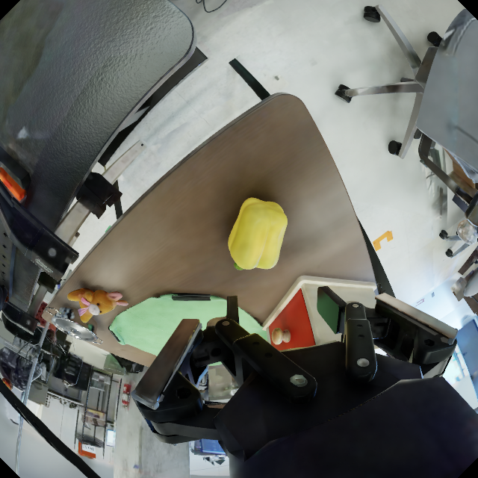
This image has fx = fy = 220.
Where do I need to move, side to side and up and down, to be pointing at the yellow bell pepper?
21 mm to the left, 38 mm up

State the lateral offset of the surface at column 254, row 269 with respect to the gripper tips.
8 mm to the left

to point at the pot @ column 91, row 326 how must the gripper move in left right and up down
294 mm to the left, 138 mm down

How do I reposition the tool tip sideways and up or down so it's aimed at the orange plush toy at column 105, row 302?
215 mm to the left, 61 mm down

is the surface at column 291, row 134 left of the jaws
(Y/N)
N

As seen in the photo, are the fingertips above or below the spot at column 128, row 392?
above

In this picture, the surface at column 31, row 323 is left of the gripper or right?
left

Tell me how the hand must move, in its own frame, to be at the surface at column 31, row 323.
370 mm to the left, 103 mm down, 68 mm forward

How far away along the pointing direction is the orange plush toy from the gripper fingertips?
102 mm

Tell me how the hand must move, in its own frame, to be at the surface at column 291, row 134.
12 mm to the right, 128 mm up, 12 mm forward

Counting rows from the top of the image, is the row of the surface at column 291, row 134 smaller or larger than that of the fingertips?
smaller

